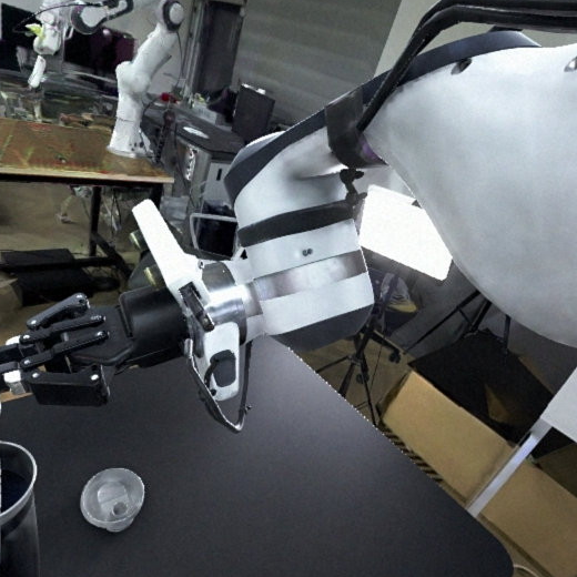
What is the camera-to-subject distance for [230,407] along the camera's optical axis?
0.826m

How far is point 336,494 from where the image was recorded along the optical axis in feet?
2.389

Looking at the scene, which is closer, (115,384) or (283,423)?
(115,384)

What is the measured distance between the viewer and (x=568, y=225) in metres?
0.122

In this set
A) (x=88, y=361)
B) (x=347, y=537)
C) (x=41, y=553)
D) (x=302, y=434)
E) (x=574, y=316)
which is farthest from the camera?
(x=302, y=434)

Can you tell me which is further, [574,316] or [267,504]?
[267,504]

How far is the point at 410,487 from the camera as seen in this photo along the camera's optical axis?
794 mm

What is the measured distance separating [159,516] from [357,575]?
30.6 centimetres

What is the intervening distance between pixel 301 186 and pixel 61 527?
0.559 meters

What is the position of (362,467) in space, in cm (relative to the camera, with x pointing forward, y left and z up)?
(80.0, -14.0, -34.4)

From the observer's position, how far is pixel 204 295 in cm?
30.3

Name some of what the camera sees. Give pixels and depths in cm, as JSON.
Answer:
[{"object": "translucent round lid", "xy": [115, 486], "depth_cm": 60.0}]

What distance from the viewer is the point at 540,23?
11.2 cm

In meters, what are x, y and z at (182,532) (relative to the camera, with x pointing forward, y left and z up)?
(0.587, 0.154, -0.351)

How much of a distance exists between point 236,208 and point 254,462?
0.544 m

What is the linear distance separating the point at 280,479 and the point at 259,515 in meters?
0.080

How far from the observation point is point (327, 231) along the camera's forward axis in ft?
1.030

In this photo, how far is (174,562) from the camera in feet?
1.805
